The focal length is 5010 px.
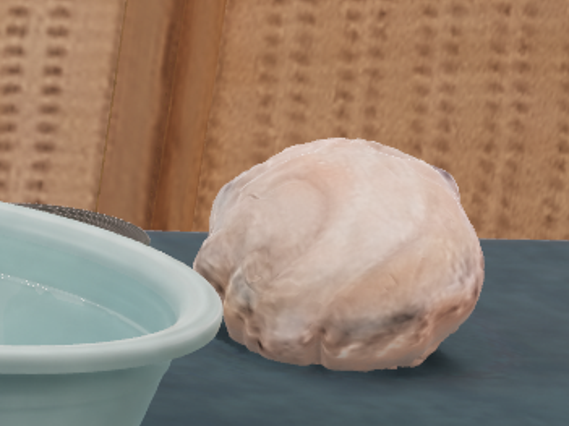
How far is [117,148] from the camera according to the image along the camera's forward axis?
2.74 m

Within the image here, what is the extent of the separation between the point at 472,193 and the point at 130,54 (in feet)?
0.91

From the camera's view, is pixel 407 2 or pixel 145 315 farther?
pixel 407 2

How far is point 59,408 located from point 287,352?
0.39 meters

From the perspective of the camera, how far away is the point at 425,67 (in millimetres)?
2857

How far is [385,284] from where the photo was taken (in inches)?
86.83

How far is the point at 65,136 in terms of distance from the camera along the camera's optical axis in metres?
2.74

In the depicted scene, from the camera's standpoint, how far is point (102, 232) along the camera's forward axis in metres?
1.99

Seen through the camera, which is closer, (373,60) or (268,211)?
(268,211)

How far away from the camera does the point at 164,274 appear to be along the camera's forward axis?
1.95 m

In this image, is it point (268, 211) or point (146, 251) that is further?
point (268, 211)

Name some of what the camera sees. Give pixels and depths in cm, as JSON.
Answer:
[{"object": "pink bath puff", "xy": [328, 277], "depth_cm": 220.5}]

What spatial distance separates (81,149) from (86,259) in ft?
2.49

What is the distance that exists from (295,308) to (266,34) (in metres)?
0.58

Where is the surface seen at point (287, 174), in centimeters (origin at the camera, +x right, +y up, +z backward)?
(0.1, 1.7, -224.3)

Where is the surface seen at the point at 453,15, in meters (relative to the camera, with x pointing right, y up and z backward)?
(0.096, 0.113, -2.860)

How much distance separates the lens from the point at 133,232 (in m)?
2.35

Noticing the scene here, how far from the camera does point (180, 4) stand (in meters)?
2.72
